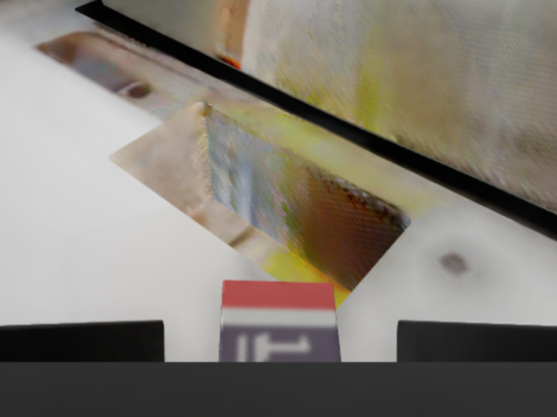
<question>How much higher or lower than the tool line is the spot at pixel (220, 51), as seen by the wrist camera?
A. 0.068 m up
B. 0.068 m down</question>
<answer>A. 0.068 m up</answer>
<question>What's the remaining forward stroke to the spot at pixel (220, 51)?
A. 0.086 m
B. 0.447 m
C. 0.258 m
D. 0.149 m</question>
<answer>A. 0.086 m</answer>
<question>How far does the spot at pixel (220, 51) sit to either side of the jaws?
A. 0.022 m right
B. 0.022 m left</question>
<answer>B. 0.022 m left</answer>
